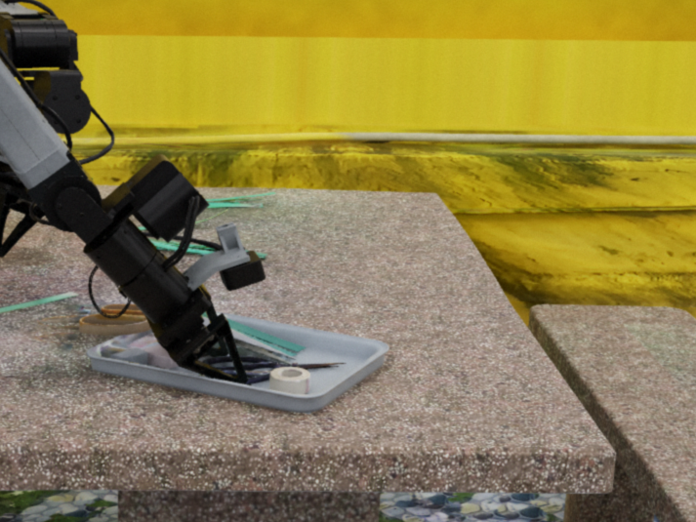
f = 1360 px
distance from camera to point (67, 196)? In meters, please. 1.31 m
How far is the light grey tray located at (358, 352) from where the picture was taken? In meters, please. 1.52 m
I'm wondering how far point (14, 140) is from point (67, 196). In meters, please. 0.07 m
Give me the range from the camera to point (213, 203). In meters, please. 2.23 m
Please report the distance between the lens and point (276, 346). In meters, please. 1.52 m
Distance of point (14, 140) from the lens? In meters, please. 1.29 m
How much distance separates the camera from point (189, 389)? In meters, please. 1.39 m
